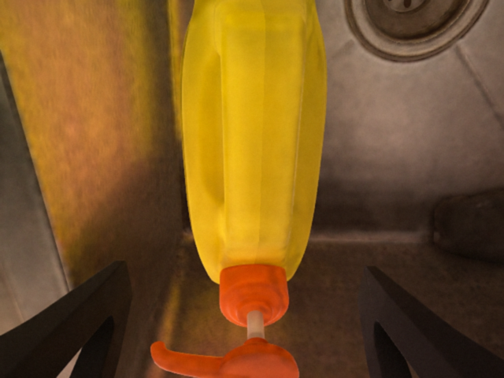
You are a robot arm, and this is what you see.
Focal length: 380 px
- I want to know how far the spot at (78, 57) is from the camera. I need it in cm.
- 15.5 cm.
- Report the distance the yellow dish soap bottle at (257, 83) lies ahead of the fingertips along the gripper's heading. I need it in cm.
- 2.5 cm.
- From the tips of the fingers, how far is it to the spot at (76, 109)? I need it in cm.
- 10.2 cm.
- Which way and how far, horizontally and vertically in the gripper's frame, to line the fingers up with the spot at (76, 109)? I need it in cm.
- Left 7.1 cm, up 2.6 cm.
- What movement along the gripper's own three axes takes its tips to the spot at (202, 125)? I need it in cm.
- Left 1.9 cm, up 2.0 cm, forward 6.7 cm.
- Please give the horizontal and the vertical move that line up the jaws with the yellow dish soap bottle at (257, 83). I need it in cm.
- Right 0.3 cm, up 4.9 cm.
